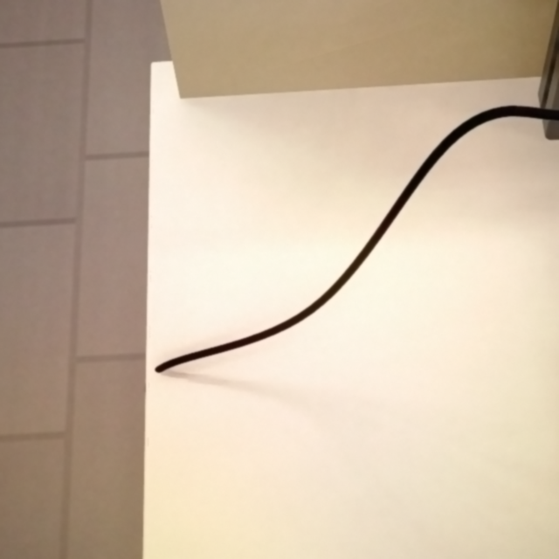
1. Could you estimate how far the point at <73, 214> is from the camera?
~1.66 m
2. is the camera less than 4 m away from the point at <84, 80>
yes
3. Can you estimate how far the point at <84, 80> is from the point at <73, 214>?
~0.22 m
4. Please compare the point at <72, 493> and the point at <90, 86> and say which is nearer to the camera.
the point at <72, 493>
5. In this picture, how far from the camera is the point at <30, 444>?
~1.51 m
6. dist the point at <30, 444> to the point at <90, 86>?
~0.54 m
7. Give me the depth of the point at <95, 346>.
~1.57 m
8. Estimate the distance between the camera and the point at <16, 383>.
~1.55 m
